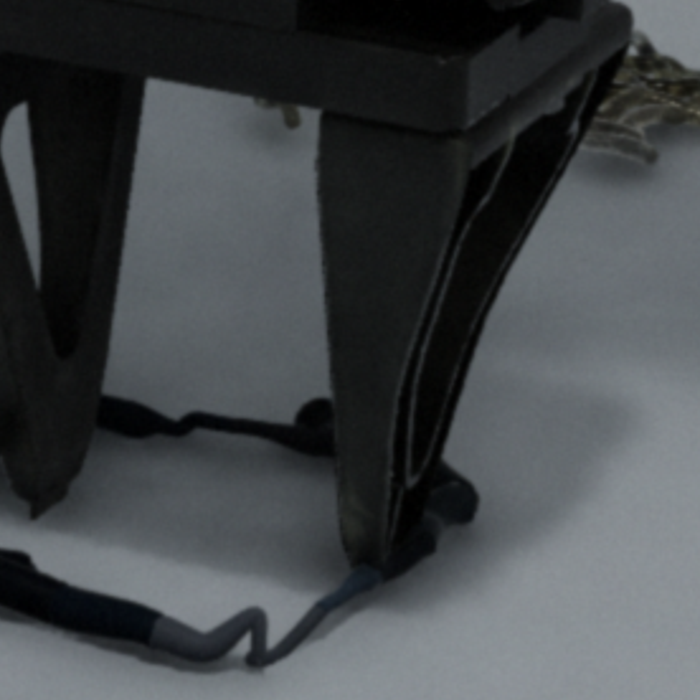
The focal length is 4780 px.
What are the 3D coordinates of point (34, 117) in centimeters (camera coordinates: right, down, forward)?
(-4.3, -3.1, 64.8)

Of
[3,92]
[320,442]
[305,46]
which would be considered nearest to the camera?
[305,46]

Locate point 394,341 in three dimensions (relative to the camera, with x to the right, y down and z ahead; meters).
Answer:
(0.006, -0.001, 0.595)

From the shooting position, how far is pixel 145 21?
58.0 cm

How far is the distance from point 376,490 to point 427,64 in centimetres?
6.9

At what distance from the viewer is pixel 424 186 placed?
576 mm

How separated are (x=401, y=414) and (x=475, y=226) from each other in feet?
0.097

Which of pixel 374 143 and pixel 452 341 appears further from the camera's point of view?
pixel 452 341

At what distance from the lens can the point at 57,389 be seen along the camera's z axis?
2.089ft

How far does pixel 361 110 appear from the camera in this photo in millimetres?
573

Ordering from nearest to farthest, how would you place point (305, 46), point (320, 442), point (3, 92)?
point (305, 46), point (3, 92), point (320, 442)

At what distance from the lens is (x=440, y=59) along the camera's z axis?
567mm

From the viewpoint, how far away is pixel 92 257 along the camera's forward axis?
64.2cm

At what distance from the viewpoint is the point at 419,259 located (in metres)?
0.584

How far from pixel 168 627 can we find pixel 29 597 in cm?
2.0

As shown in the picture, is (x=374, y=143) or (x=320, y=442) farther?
(x=320, y=442)

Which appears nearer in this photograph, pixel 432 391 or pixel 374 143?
pixel 374 143

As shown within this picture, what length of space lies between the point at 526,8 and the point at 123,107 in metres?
0.080

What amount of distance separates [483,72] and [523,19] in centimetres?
2.1

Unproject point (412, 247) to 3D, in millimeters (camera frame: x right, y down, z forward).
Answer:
(8, -13, 583)

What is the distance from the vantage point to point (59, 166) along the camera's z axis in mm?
646

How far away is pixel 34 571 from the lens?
0.611 metres
